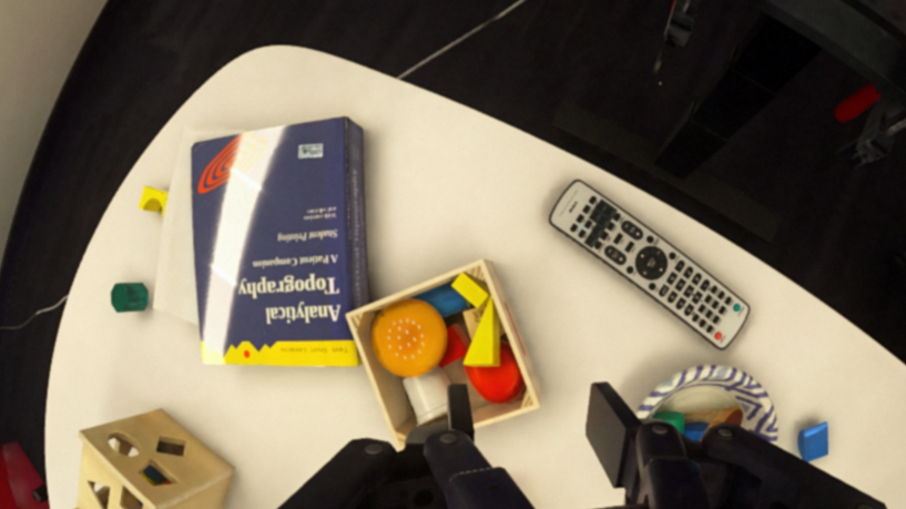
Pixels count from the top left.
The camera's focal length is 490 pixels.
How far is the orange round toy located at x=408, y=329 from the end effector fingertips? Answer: 0.258 metres
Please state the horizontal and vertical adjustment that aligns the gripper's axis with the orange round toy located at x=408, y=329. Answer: 0.059 metres left, 0.045 metres down
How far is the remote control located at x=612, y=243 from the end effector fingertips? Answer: 0.280 metres
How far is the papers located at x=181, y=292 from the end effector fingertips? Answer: 0.447 metres
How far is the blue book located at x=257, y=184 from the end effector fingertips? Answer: 0.387 metres
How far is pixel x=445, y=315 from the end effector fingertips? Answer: 0.276 metres
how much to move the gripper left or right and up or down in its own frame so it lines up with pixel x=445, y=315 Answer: 0.027 metres left, 0.038 metres down
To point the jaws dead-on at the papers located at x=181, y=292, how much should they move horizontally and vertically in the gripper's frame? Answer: 0.316 metres left, 0.030 metres down
